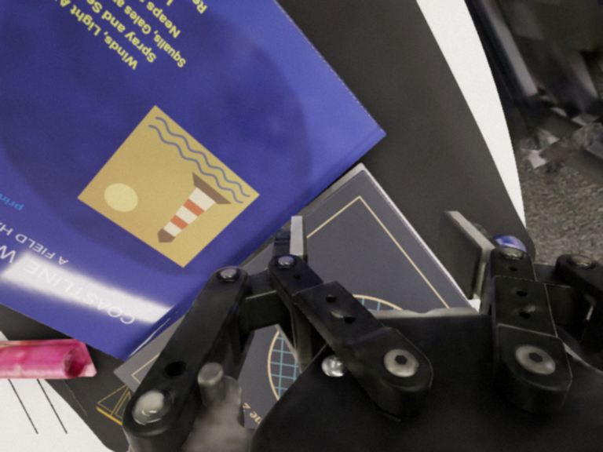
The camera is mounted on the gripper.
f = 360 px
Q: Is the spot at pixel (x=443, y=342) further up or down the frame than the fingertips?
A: Down
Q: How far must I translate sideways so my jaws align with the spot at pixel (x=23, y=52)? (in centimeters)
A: 16.2cm left
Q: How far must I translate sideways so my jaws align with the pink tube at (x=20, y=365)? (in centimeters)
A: 26.9cm left
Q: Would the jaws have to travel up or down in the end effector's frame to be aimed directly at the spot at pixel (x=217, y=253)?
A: Down
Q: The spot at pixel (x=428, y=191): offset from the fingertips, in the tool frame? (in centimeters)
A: 5.9cm right / 1.4cm down / 8.8cm forward
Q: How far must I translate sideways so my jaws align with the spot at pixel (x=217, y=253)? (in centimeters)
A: 8.7cm left
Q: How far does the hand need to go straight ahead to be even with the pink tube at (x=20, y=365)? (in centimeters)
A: Roughly 7.6cm
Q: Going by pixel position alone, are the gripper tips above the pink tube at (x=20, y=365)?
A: Yes
